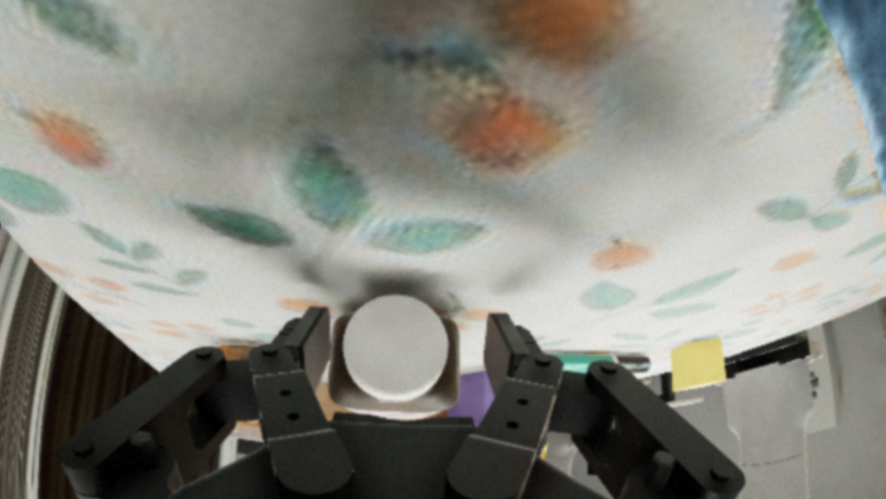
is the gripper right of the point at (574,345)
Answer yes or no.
no

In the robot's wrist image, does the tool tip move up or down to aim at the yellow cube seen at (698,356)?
down

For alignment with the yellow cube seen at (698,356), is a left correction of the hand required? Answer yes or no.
no

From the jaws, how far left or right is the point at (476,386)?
right by 57 mm

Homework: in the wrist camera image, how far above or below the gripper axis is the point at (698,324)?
down by 29 mm

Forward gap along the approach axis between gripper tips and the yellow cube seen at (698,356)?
93 mm

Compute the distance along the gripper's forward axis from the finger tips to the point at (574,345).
96 mm

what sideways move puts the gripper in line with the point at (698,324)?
right by 184 mm

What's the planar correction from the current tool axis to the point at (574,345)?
right by 110 mm; down by 54 mm

